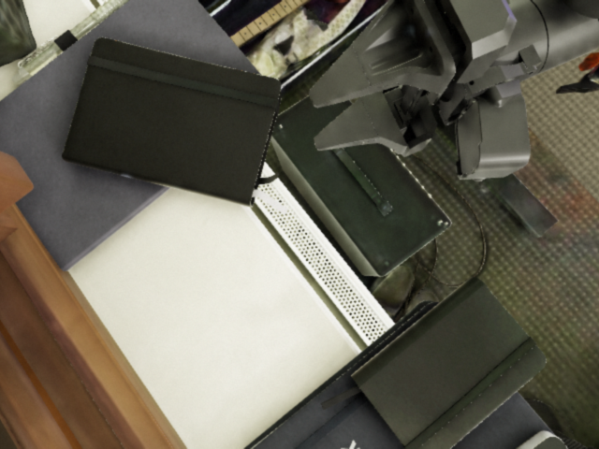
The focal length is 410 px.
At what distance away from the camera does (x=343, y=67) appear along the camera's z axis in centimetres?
23.9

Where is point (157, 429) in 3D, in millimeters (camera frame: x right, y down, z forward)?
(-97, 140, 278)

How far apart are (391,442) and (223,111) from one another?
0.255m

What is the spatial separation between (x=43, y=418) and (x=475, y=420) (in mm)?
284

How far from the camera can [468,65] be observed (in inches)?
8.13

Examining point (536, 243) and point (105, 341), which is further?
point (536, 243)

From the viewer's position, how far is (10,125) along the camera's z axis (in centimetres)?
31.7

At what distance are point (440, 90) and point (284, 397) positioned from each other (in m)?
0.229

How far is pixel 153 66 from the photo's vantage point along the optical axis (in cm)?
29.8

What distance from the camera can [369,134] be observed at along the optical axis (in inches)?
13.26

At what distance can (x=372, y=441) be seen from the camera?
0.272 m

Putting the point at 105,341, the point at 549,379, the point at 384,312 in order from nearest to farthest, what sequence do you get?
the point at 105,341
the point at 384,312
the point at 549,379

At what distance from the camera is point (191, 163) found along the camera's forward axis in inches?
11.50

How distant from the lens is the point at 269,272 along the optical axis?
0.308 metres

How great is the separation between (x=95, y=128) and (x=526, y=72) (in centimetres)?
29.5

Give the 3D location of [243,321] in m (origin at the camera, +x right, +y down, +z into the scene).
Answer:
(-0.041, 0.072, 0.303)

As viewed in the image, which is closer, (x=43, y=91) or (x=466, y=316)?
(x=466, y=316)

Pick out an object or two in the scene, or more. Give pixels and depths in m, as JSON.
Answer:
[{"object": "black book", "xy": [140, 124], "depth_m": 0.295}, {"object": "black notebook", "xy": [438, 384], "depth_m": 0.259}]
